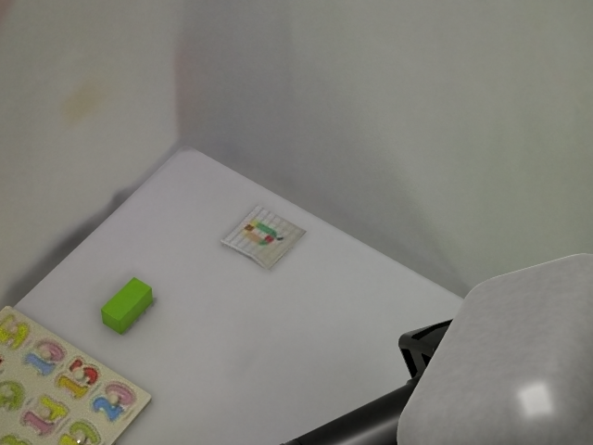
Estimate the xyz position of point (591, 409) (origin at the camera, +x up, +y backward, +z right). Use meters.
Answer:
(-0.089, -0.586, 0.140)

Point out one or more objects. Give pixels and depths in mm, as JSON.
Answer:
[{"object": "green rectangular block", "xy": [118, 305], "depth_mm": 1485}, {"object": "small picture card", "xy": [258, 238], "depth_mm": 1598}]

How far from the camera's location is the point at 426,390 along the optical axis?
0.626 metres

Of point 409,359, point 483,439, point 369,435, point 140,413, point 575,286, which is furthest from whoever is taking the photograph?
point 140,413

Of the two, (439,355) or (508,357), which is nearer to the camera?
(508,357)

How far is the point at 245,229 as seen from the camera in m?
1.605

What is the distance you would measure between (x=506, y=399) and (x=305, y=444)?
492 mm

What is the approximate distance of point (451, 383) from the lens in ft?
2.030

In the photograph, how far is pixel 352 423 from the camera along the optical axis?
106.8 centimetres

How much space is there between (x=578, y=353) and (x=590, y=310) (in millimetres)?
35

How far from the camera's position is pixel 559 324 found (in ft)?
2.028

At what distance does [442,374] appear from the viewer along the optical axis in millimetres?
633

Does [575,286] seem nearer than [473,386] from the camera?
No

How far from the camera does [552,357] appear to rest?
59.7 cm

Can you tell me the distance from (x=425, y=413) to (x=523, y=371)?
0.180 ft

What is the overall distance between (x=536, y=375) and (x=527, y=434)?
0.094ft

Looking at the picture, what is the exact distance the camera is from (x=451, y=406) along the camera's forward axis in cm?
60.5

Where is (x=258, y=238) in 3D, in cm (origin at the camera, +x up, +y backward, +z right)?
(-2.1, -159.8, -5.0)
